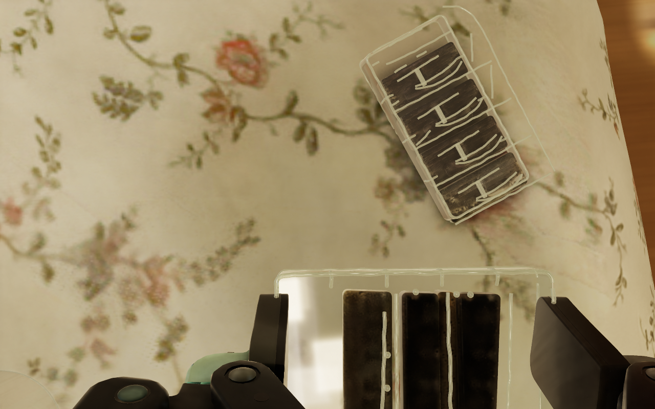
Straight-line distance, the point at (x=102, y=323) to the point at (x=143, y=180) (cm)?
6.8cm

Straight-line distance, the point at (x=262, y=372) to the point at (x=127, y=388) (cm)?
2.3cm

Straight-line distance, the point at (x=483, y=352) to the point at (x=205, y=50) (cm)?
19.1cm

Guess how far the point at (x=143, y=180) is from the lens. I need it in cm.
29.4cm

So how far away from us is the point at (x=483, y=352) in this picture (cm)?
15.7cm

